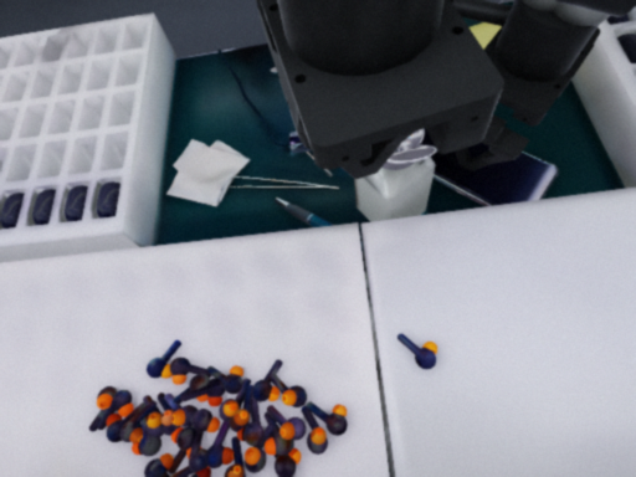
Along the optical axis, what's the offset from point (x=488, y=3) to the tweezers at (x=290, y=188)?
A. 27 centimeters
B. 16 centimeters
B.
The earbud at (x=237, y=467) and the white cloth at (x=203, y=174): which is further from the camera?
A. the white cloth
B. the earbud
A.
What's the distance to point (x=384, y=240) from the camera position?
A. 37 centimeters
B. 56 centimeters
A.
Distance from camera to point (x=40, y=216) minus distance to point (x=37, y=472): what is it?
A. 3 centimeters
B. 6 centimeters
C. 10 centimeters
D. 17 centimeters
C.
Distance, the earbud at (x=237, y=467) to the white cloth at (x=203, y=174)?
A. 18 centimeters
B. 32 centimeters
B.
Work out how far point (x=598, y=195) is from the camera's viewpoint.
A. 60 centimeters
B. 22 centimeters
C. 36 centimeters
D. 100 centimeters
C.
